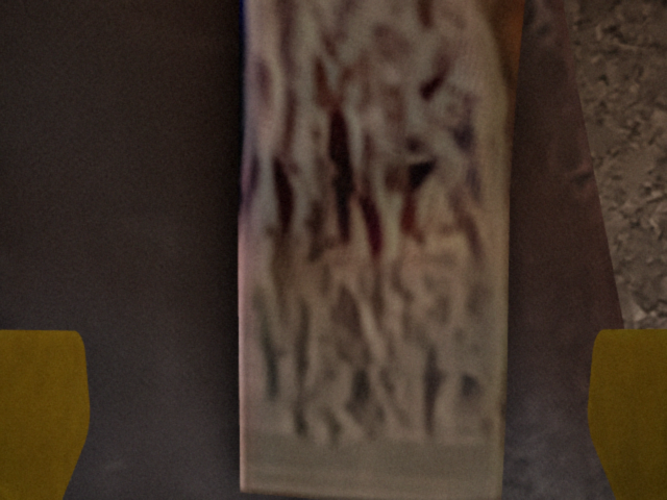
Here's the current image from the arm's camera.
Q1. is the point at (365, 190) closer than 30 centimetres to the camera
(yes/no)
A1. yes

Q2. At what distance from the camera does the point at (462, 299) appear? Roughly is fine. Tell me briefly.
A2. Maybe 15 centimetres.

Q3. Tell which is farther away: the point at (249, 55) or the point at (633, 470). Tell me briefly.
A3. Looks like the point at (249, 55).

